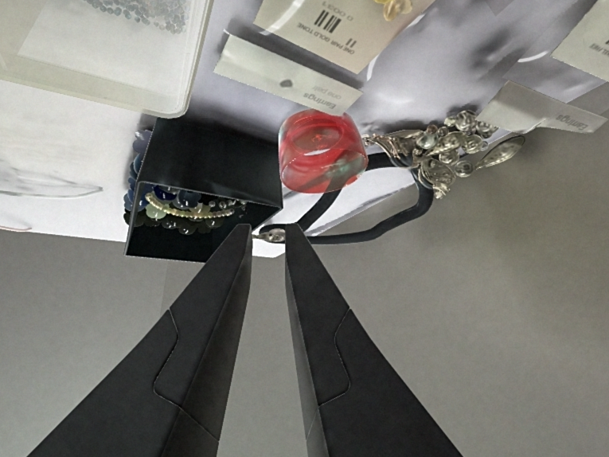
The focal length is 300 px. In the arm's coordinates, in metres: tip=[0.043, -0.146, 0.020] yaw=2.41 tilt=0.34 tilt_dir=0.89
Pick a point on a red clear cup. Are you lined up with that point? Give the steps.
Red clear cup: at (305, 123)
Where the gripper would land: (272, 82)
Offset right in the image ≈ 0.014 m
Offset up in the image ≈ -0.022 m
Image right, in the arm's axes = (cos(yaw), sin(yaw)) = (cos(2.41), sin(2.41)) = (-0.744, 0.668)
Image up, in the arm's axes = (-sin(yaw), cos(yaw)) = (-0.668, -0.744)
Move = offset right × image right + offset up × image up = 0.014 × (-0.744, 0.668) + (-0.022) × (-0.668, -0.744) = (0.004, 0.026) m
Target = tip + move = (0.043, -0.146) + (0.004, 0.026) = (0.047, -0.120) m
Length of the move = √(0.004² + 0.026²) = 0.026 m
Lined up (within 0.02 m)? 0.026 ≥ 0.02, so no
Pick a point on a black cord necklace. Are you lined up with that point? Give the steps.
Black cord necklace: at (431, 172)
Where the gripper would land: (272, 82)
Offset right in the image ≈ 0.093 m
Offset up in the image ≈ -0.068 m
Image right, in the arm's axes = (cos(yaw), sin(yaw)) = (cos(2.41), sin(2.41)) = (-0.744, 0.668)
Image up, in the arm's axes = (-sin(yaw), cos(yaw)) = (-0.668, -0.744)
Move = offset right × image right + offset up × image up = 0.093 × (-0.744, 0.668) + (-0.068) × (-0.668, -0.744) = (-0.024, 0.113) m
Target = tip + move = (0.043, -0.146) + (-0.024, 0.113) = (0.019, -0.033) m
Length of the move = √((-0.024)² + 0.113²) = 0.116 m
Lined up (within 0.02 m)? 0.116 ≥ 0.02, so no
